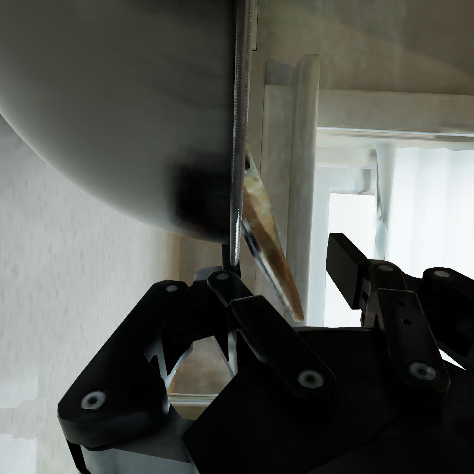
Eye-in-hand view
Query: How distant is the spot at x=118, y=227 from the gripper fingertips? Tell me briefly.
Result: About 11.1 cm.
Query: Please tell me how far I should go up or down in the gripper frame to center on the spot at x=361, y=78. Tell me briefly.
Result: Looks like 9.5 cm up.
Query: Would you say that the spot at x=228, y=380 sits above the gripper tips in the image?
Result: No.
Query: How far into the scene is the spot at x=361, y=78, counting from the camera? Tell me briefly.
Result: It's 47.5 cm away.
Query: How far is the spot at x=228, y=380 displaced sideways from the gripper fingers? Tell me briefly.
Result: Approximately 2.1 cm to the left.
